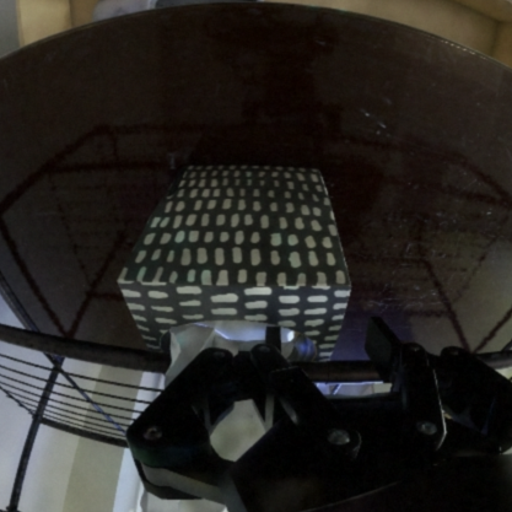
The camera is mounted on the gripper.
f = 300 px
Query: Is the gripper going to be short of the spot at (10, 166) even after moving 20 centimetres in the direction it points?
Result: no
Query: If the end effector should aim straight at the spot at (171, 206), what in-plane move is needed?
Result: left 9.1 centimetres and up 7.0 centimetres
Query: Looking at the wrist feed, should the fingers be moved up or down to point at the spot at (10, 166)?
Result: up
Query: What distance lies between the spot at (49, 301) and the tips of the gripper?
Result: 39.2 centimetres
Query: How far forward is the spot at (171, 206), measured from the fingertips along where the gripper points?
Result: 1.9 centimetres
Query: Which way is the spot at (10, 166) from the fingertips, left or right, and how far?
Result: left 29.3 centimetres
